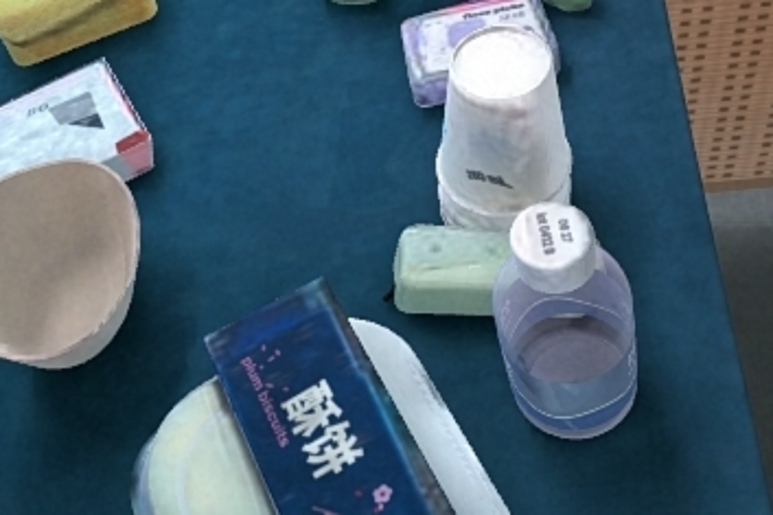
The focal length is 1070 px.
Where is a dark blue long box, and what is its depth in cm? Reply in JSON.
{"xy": [301, 406], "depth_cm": 41.7}
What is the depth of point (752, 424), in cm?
50.5
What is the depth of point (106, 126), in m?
0.64
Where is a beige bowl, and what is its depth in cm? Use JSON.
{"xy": [29, 292], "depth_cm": 56.9}
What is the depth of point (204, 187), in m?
0.63
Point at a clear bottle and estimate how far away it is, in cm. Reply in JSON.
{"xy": [579, 382], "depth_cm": 45.9}
